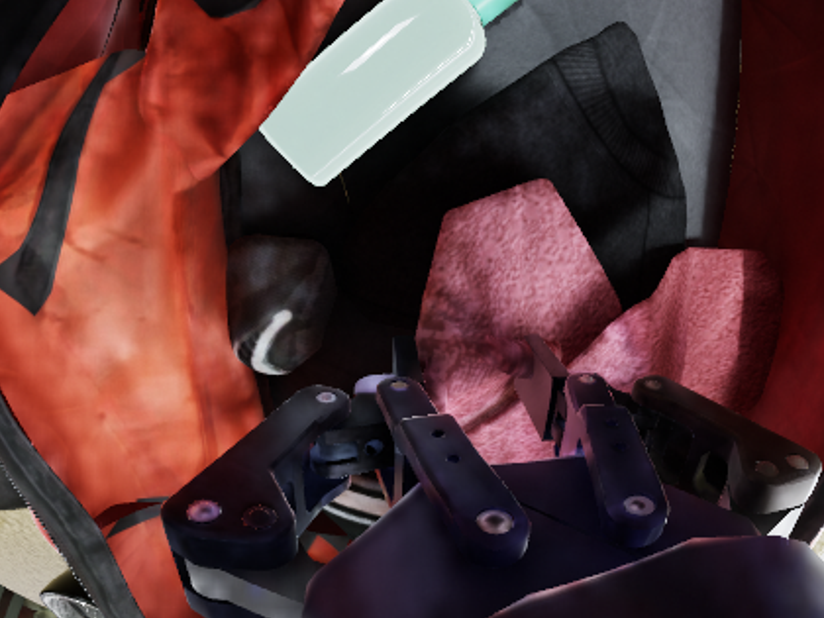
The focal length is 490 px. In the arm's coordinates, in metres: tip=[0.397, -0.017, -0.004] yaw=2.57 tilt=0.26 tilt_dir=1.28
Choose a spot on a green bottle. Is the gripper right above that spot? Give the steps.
Green bottle: pixel (450, 36)
Going straight down, the gripper lands at: (443, 301)
Gap right in the picture ≈ -0.002 m
Gap up in the picture ≈ 0.106 m
Picture right, in the arm's axes = (cos(yaw), sin(yaw)) = (cos(2.57), sin(2.57)) = (-0.841, 0.541)
Picture up, in the arm's axes = (-sin(yaw), cos(yaw)) = (-0.541, -0.841)
Move = gap right × picture right + gap up × picture up = -0.002 × (-0.841, 0.541) + 0.106 × (-0.541, -0.841) = (-0.056, -0.090) m
Target = tip + move = (0.397, -0.017) + (-0.056, -0.090) = (0.341, -0.107) m
Length of the move = √((-0.056)² + (-0.090)²) = 0.106 m
Lined up (within 0.02 m)? 0.106 ≥ 0.02, so no
